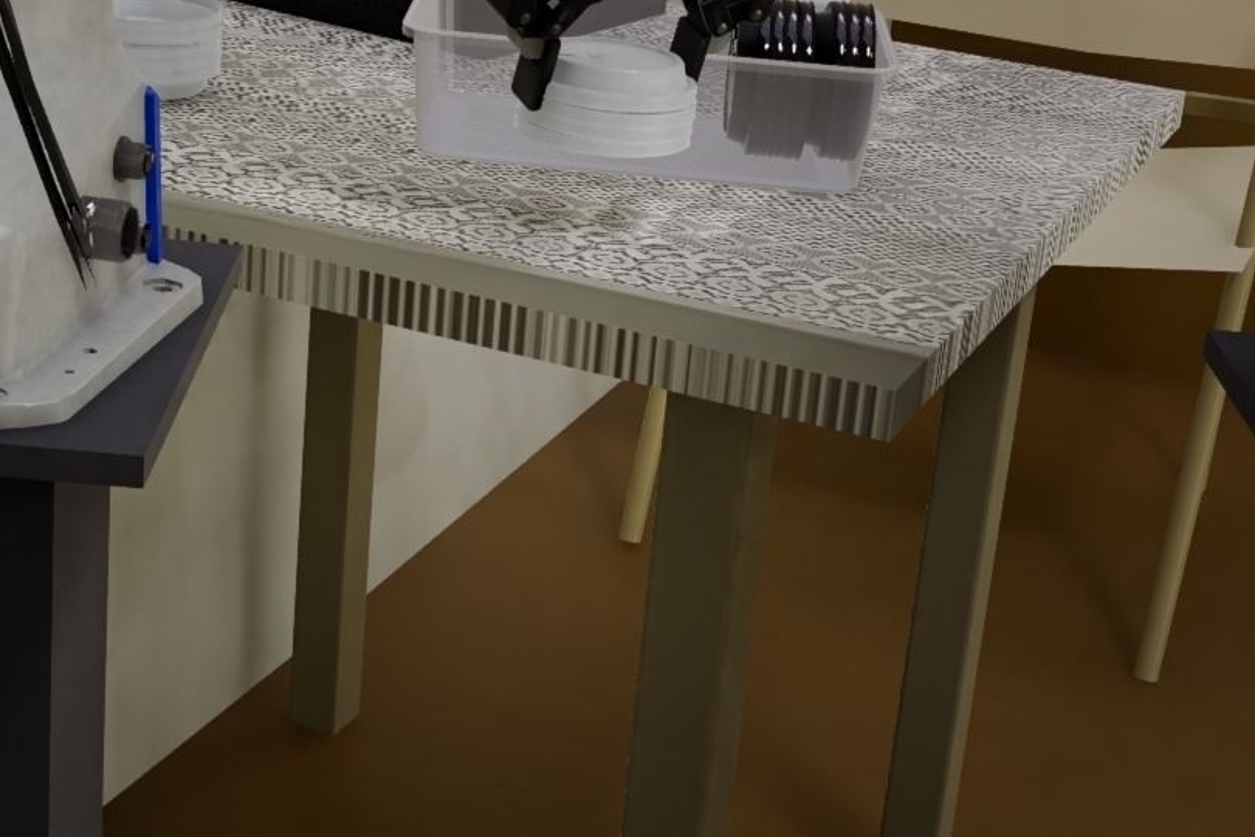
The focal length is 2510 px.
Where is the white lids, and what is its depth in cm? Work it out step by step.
Location: (629, 93)
Endpoints: (545, 88), (695, 109)
Apparent size = sqrt((695 - 545)**2 + (109 - 88)**2) = 151 px
Actual size ~ 7.2 cm
Distance = focal length * actual size / apparent size = 2510 * 7.2 / 151 = 119.7 cm
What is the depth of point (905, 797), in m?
1.649
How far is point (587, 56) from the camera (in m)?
1.152
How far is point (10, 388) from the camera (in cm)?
86.9
